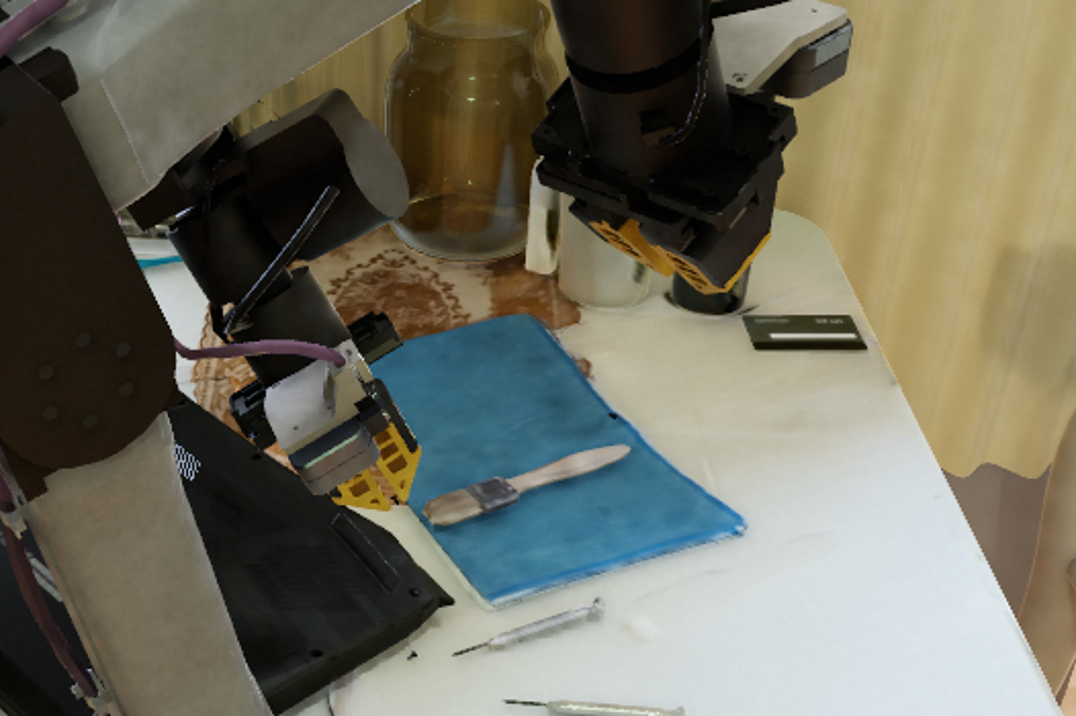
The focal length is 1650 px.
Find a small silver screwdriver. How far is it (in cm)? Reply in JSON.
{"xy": [592, 708], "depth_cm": 93.4}
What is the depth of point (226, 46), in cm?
50.3
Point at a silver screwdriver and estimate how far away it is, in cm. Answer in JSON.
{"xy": [524, 633], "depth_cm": 98.7}
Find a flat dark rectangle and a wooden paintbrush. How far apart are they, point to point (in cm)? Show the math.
Flat dark rectangle: at (829, 328), depth ≈ 128.6 cm
Wooden paintbrush: at (465, 502), depth ≈ 107.9 cm
Offset in the image plane ≈ 32.9 cm
Depth offset = 128.6 - 107.9 = 20.7 cm
Distance = √(offset in the image plane² + depth offset²) = √(32.9² + 20.7²) = 38.9 cm
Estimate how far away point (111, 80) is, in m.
0.482
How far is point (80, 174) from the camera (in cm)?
47.6
